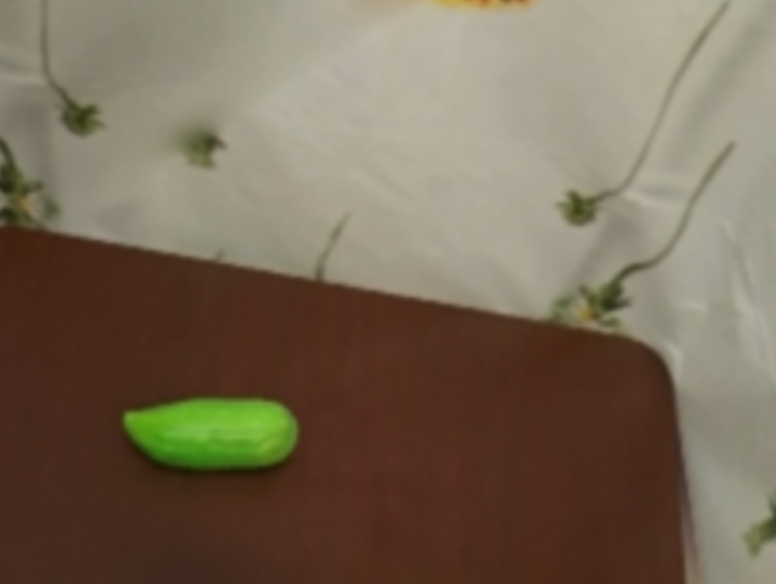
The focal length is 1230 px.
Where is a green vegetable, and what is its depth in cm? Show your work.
Position in the image: (261, 440)
Edge pixels: (129, 435), (296, 435)
Apparent size = 296 − 129 = 167 px
True size ≈ 12.2 cm
Distance = focal length × true size / apparent size = 1230 × 12.2 / 167 = 89.9 cm
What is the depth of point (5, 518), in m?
0.871
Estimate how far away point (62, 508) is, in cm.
88.4
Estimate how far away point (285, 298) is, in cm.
102.3
